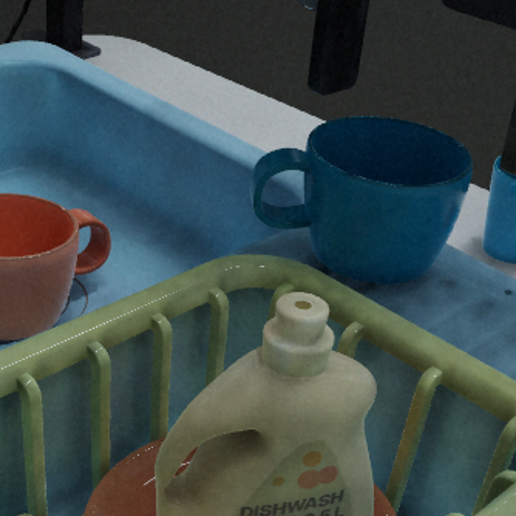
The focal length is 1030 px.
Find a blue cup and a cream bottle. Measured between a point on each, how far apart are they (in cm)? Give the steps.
Blue cup: pixel (362, 183), depth ≈ 33.2 cm
Cream bottle: pixel (294, 481), depth ≈ 27.4 cm
Offset in the image plane ≈ 9.0 cm
Depth offset = 33.2 − 27.4 = 5.8 cm
Straight-line distance = √(offset in the image plane² + depth offset²) = √(9.0² + 5.8²) = 10.7 cm
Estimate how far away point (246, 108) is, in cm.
74.9
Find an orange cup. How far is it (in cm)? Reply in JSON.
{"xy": [0, 295], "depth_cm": 39.6}
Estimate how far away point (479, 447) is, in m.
0.319
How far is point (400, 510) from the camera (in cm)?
35.0
